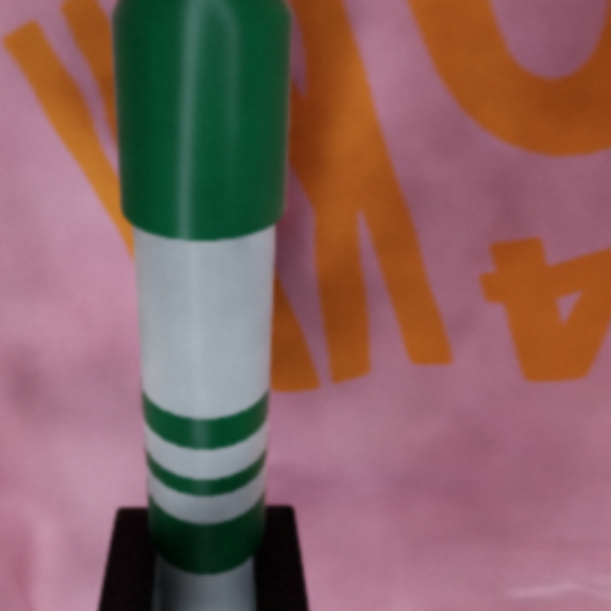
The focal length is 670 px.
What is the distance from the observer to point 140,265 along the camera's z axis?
7.7 centimetres

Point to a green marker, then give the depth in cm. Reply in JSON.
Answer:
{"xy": [203, 347], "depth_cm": 7.9}

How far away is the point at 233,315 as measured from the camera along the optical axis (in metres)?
0.078

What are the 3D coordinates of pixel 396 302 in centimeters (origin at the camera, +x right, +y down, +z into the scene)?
(1.7, -0.1, 13.3)

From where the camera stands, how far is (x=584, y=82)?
112 mm

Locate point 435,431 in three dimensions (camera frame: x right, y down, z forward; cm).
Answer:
(2.7, 2.6, 15.3)

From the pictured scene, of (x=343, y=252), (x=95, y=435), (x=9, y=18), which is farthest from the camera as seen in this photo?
(x=95, y=435)

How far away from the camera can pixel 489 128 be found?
0.115m

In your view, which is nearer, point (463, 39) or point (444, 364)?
point (463, 39)

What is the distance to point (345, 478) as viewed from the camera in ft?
0.534

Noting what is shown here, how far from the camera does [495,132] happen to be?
0.116 metres

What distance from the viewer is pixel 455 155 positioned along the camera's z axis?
0.390 ft

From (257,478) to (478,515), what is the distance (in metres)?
0.084

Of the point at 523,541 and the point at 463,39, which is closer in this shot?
the point at 463,39

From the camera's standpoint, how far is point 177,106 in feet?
0.204

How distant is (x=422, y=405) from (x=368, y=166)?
2.16 inches

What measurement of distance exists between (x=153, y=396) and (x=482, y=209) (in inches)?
2.79

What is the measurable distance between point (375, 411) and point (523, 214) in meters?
0.053
